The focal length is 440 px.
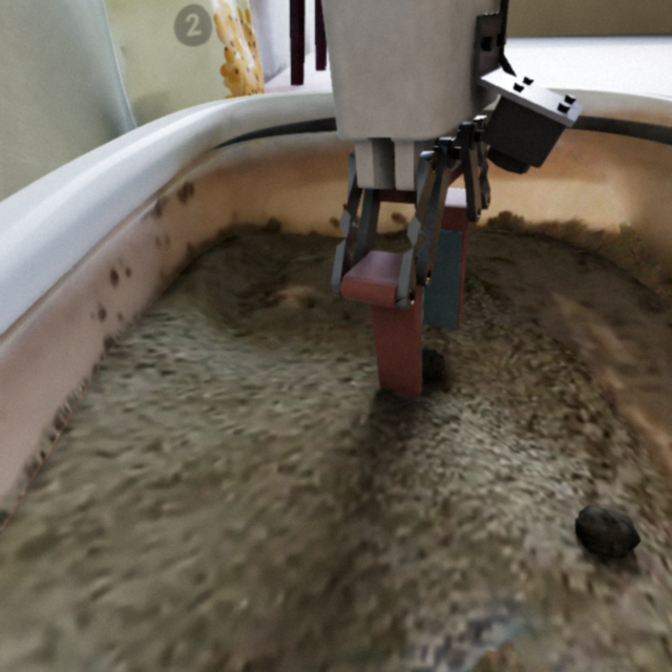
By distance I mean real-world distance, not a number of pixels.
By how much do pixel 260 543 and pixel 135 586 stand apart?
0.041 meters

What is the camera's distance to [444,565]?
154mm

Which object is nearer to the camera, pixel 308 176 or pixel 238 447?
pixel 238 447

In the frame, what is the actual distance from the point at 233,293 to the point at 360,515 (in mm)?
203

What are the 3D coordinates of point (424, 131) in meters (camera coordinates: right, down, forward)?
(0.028, -0.064, 0.138)

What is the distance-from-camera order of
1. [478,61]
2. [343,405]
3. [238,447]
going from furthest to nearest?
[343,405] > [238,447] > [478,61]

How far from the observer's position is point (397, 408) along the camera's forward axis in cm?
20.9

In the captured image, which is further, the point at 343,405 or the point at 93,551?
the point at 343,405

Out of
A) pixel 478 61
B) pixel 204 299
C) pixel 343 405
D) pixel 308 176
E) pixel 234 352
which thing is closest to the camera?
pixel 478 61

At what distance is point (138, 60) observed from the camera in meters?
0.507

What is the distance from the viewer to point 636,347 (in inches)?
10.56

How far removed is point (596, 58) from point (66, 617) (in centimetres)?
208.6

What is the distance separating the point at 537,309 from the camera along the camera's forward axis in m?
0.304

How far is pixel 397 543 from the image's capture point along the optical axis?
0.520 feet

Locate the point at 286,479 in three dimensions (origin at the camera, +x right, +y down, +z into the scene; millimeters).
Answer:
(-20, 57, 174)

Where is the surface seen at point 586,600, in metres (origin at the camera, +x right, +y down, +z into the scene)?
(0.082, 0.087, 0.145)

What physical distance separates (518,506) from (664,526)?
0.061 meters

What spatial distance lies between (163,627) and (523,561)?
0.120 meters

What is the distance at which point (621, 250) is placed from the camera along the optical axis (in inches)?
13.39

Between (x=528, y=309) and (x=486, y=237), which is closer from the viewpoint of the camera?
(x=528, y=309)

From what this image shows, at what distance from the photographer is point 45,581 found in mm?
139

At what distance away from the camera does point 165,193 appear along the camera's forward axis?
0.285 m

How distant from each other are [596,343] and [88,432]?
11.23 inches
